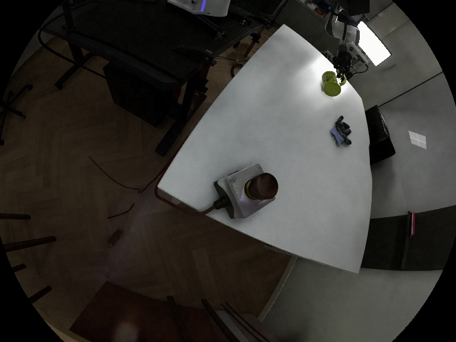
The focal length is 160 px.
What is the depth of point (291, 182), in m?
0.38
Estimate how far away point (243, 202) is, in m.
0.26
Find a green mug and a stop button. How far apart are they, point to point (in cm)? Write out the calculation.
Green mug: pixel (328, 82), depth ≈ 52.8 cm
Stop button: pixel (251, 195), depth ≈ 25.7 cm
Difference across the image ≈ 56.8 cm
Depth difference = 52.8 − 25.7 = 27.1 cm
Straight-line distance = √(difference across the image² + depth difference²) = √(56.8² + 27.1²) = 62.9 cm
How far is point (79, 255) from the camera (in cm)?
62.3
